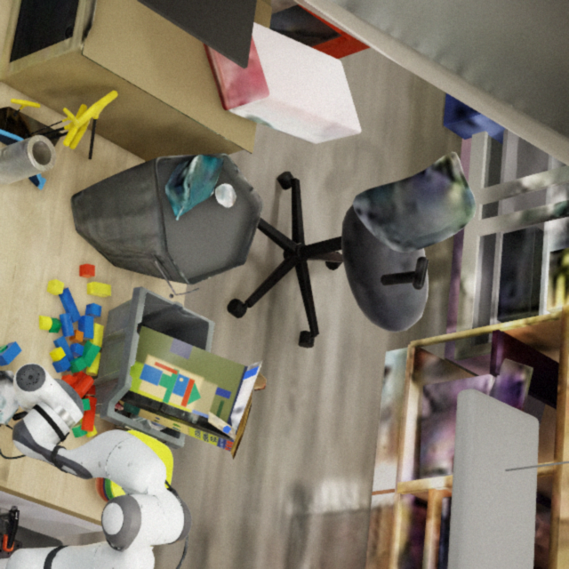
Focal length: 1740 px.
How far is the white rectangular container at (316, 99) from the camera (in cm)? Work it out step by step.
Real size: about 44.7 cm
Edge pixels: (206, 52), (356, 112)
Size in the image = sqrt((356 - 206)^2 + (112 - 52)^2) = 162 px
Distance from the camera = focal length * real size / size in the image = 1740 * 44.7 / 162 = 480.1 cm
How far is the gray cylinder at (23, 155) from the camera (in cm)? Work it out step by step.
Real size: about 9.2 cm
Edge pixels: (19, 141), (31, 176)
Size in the image = sqrt((31 - 19)^2 + (176 - 141)^2) = 37 px
Distance from the camera = focal length * real size / size in the image = 1740 * 9.2 / 37 = 432.6 cm
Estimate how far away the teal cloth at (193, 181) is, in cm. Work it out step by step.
Real size: about 12.1 cm
Edge pixels: (180, 162), (206, 199)
Size in the image = sqrt((206 - 180)^2 + (199 - 162)^2) = 45 px
Distance from the camera = focal length * real size / size in the image = 1740 * 12.1 / 45 = 467.9 cm
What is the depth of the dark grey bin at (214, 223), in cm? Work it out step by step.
Real size: about 43.6 cm
Edge pixels: (104, 257), (250, 184)
Size in the image = sqrt((250 - 104)^2 + (257 - 184)^2) = 163 px
Distance from the camera = focal length * real size / size in the image = 1740 * 43.6 / 163 = 465.4 cm
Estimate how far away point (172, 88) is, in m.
4.476
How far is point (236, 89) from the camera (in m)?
4.553
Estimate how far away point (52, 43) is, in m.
4.353
